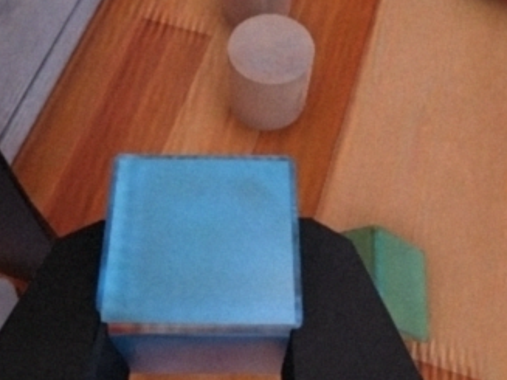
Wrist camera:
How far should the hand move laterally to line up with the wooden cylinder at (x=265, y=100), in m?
right by 0.016 meters
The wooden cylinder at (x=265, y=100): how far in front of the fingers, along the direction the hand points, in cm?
9.8 centimeters
